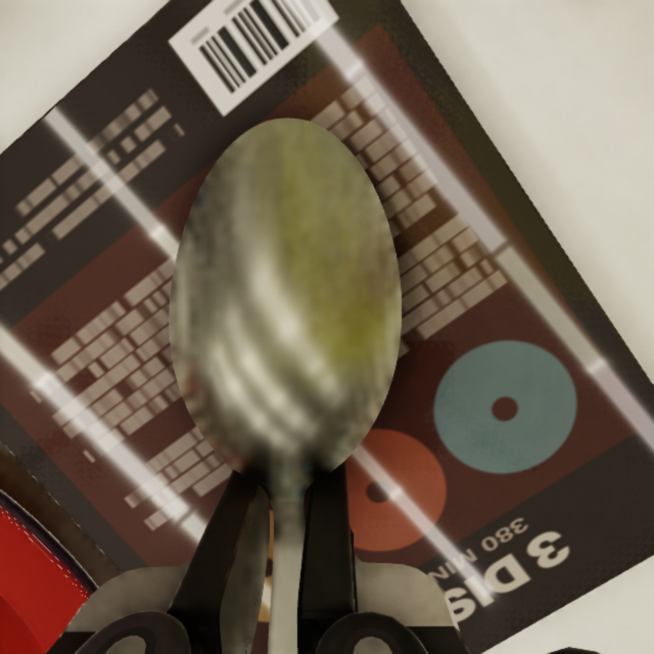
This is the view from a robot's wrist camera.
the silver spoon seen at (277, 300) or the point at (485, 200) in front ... The silver spoon seen at (277, 300).
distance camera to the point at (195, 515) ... 9 centimeters.
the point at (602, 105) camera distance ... 9 centimeters.
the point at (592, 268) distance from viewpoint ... 10 centimeters.
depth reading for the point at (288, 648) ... 8 centimeters.
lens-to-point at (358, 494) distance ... 9 centimeters.
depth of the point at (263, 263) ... 6 centimeters.
